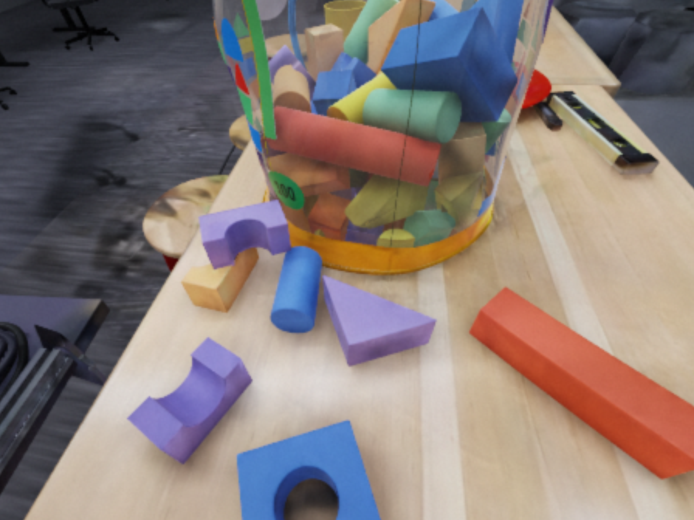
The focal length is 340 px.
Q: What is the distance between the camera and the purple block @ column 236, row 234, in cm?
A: 32.1
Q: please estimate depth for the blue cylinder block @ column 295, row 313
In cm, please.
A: 29.1
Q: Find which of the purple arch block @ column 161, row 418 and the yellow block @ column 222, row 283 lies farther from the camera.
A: yellow block
